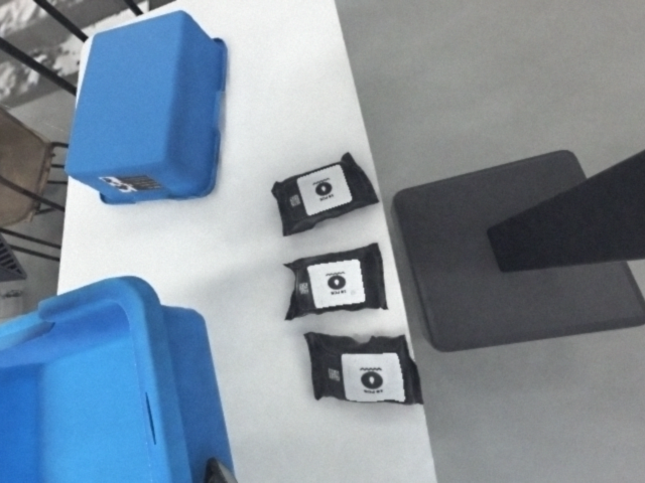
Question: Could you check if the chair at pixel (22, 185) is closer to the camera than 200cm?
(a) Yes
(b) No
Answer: a

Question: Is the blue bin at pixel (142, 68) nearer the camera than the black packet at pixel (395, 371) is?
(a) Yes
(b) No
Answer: b

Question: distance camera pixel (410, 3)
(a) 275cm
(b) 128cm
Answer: b

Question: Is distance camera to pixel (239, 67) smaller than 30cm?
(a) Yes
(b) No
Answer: b

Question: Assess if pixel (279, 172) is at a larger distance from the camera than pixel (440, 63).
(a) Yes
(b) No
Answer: b

